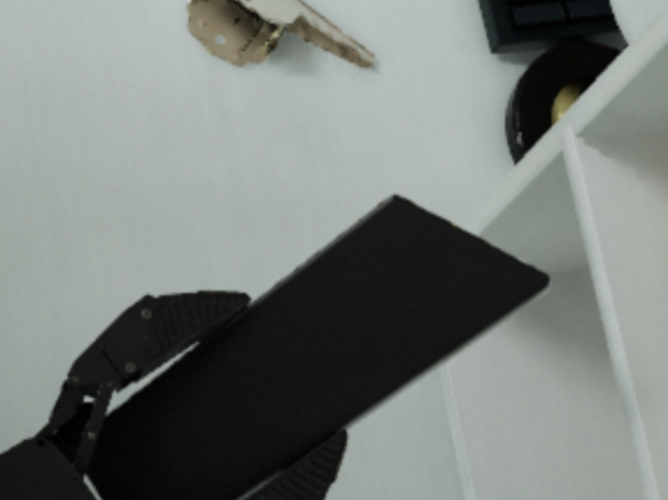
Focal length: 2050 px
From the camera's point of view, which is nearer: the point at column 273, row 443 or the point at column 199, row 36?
point at column 273, row 443

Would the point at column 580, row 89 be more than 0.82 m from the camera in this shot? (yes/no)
Yes.

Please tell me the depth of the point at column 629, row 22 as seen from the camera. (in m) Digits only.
1.17

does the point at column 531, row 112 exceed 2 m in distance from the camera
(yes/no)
No.

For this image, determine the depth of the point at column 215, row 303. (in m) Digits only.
0.98

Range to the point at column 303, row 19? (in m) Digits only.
1.35

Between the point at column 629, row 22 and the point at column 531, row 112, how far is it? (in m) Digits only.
0.20

